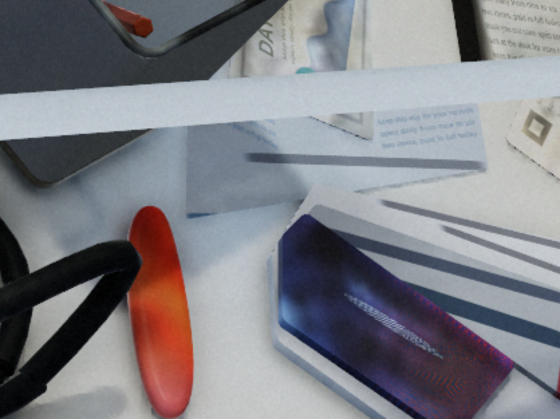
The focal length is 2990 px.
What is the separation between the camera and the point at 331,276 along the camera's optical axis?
3.404 ft

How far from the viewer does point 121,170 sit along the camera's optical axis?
103.9 centimetres

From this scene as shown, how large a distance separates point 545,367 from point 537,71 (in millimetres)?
352

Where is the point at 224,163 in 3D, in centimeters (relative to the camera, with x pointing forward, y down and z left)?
(105.7, -1.6, 2.0)

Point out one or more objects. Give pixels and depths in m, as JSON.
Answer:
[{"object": "card", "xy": [492, 311], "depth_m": 1.058}, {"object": "dark purple rectangle", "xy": [406, 355], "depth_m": 1.031}]

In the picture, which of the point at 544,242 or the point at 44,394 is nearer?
the point at 44,394

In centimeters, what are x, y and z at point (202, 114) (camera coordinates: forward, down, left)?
(66.7, -2.1, 1.7)

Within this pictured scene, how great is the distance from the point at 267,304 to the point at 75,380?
0.272 feet

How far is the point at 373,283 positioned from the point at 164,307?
0.269ft

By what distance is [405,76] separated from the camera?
2.287ft

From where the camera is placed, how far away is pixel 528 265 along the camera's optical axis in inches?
42.56

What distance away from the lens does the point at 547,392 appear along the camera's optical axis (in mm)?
1052

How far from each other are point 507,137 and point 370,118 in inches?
2.25

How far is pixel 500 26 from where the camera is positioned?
3.765ft

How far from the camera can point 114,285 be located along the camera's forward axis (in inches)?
37.08

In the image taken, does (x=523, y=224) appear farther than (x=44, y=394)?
Yes

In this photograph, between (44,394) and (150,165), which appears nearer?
(44,394)

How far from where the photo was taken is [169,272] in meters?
1.012
